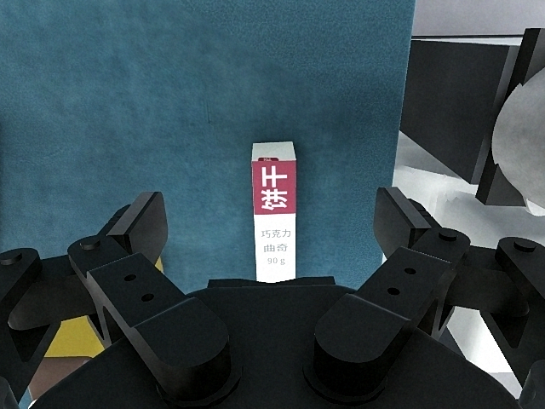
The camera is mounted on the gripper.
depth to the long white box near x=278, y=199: 35 centimetres.
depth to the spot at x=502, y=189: 38 centimetres.
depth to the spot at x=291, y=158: 34 centimetres.
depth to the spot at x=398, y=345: 6 centimetres.
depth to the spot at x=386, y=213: 13 centimetres.
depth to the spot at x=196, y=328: 6 centimetres.
